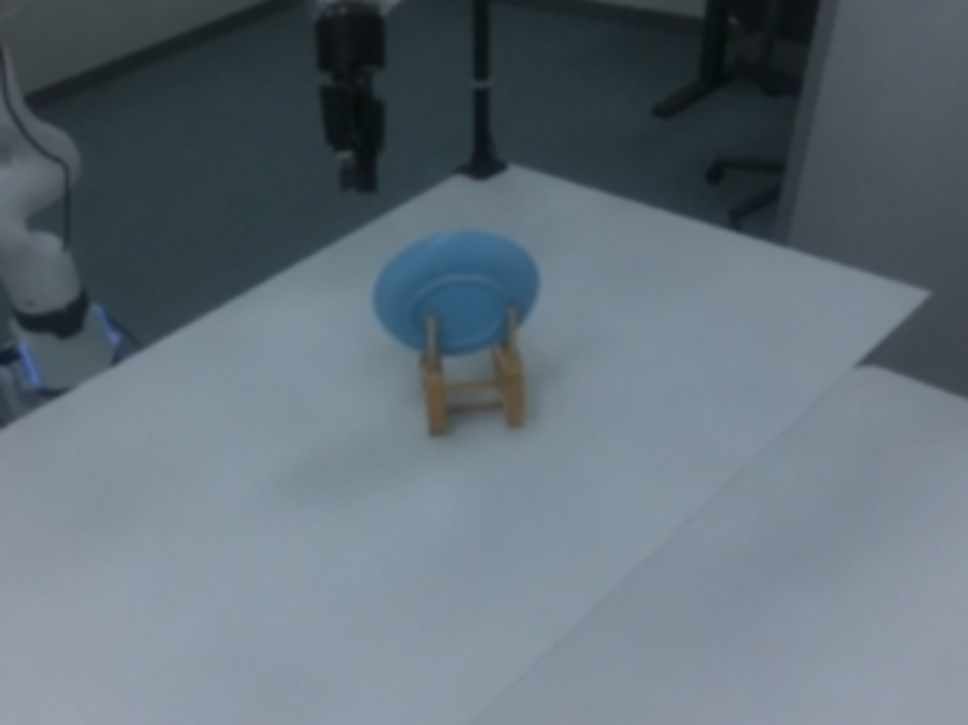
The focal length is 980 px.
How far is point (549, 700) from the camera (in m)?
0.932
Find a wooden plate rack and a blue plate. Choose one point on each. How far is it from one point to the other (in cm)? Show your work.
Wooden plate rack: at (512, 375), depth ≈ 118.2 cm
Blue plate: at (464, 309), depth ≈ 114.4 cm
Gap across the image ≈ 9.7 cm
Depth gap = 118.2 − 114.4 = 3.8 cm
Total distance = √(gap across the image² + depth gap²) = √(9.7² + 3.8²) = 10.4 cm
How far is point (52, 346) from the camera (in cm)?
158.8
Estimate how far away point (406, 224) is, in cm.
167.8
